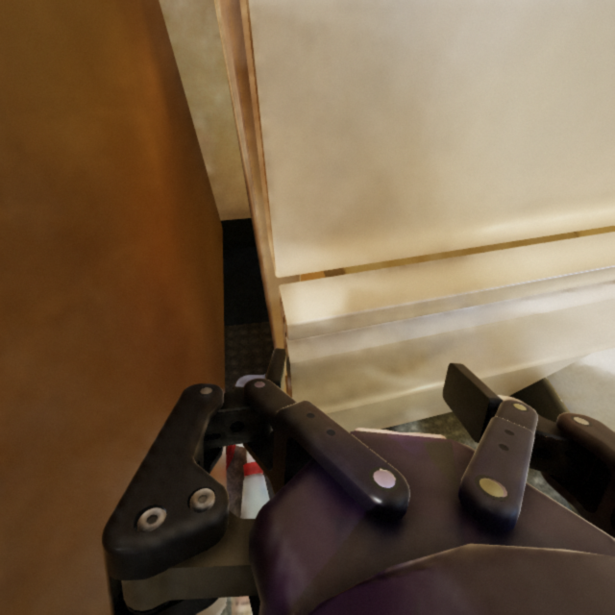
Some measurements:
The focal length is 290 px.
Prompt: In terms of depth, which comes first from the camera: the spot at pixel <124, 40> or the spot at pixel <513, 204>? Answer in a sentence.
Response: That's the spot at pixel <513, 204>.

Prompt: depth of the spot at pixel <341, 459>
Answer in a sentence.
Response: Its depth is about 7 centimetres.

Prompt: How much extra depth does the spot at pixel <586, 292> have over the spot at pixel <408, 6>? Tell me briefly.
Response: About 10 centimetres.

